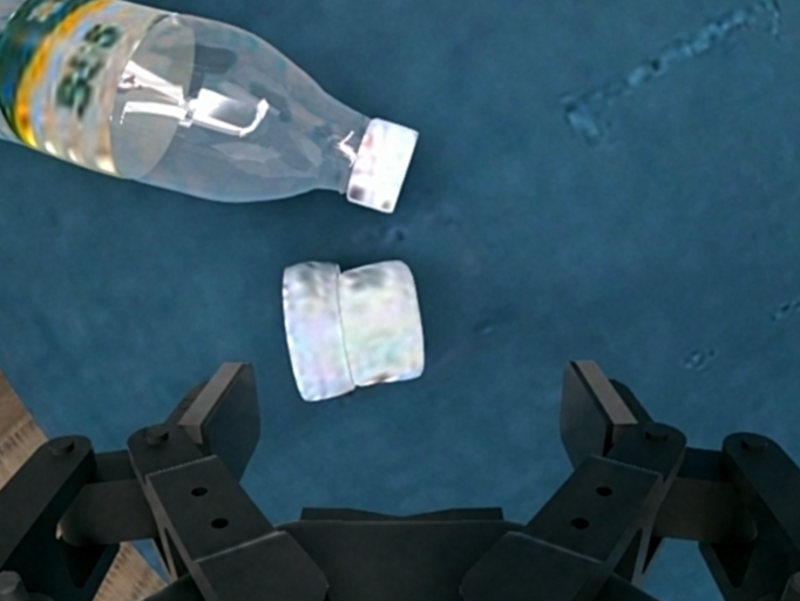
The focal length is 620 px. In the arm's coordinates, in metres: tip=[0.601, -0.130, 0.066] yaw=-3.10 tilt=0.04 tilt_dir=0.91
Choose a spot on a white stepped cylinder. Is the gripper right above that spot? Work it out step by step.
White stepped cylinder: at (381, 304)
Going straight down, the gripper lands at: (416, 304)
Offset right in the image ~ -0.013 m
Offset up in the image ~ 0.001 m
Image right, in the arm's axes = (cos(yaw), sin(yaw)) = (cos(-3.10), sin(-3.10)) = (-0.999, -0.042)
Image up, in the arm's axes = (-sin(yaw), cos(yaw)) = (0.042, -0.999)
Move = offset right * image right + offset up * image up = -0.013 * (-0.999, -0.042) + 0.001 * (0.042, -0.999) = (0.013, 0.000) m
New position = tip + move = (0.601, -0.130) + (0.013, 0.000) = (0.614, -0.130) m
Distance to move = sqrt(0.013**2 + 0.000**2) = 0.013 m
Lined up (within 0.02 m)? 0.013 < 0.02, so yes
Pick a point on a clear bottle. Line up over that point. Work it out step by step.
Clear bottle: at (146, 82)
Going straight down, the gripper lands at: (416, 304)
Offset right in the image ~ -0.088 m
Offset up in the image ~ 0.084 m
Image right, in the arm's axes = (cos(yaw), sin(yaw)) = (cos(-3.10), sin(-3.10)) = (-0.999, -0.042)
Image up, in the arm's axes = (-sin(yaw), cos(yaw)) = (0.042, -0.999)
Move = offset right * image right + offset up * image up = -0.088 * (-0.999, -0.042) + 0.084 * (0.042, -0.999) = (0.091, -0.080) m
New position = tip + move = (0.601, -0.130) + (0.091, -0.080) = (0.692, -0.210) m
Distance to move = sqrt(0.091**2 + (-0.080)**2) = 0.121 m
Lined up before the move (within 0.02 m)? 0.121 >= 0.02, so no
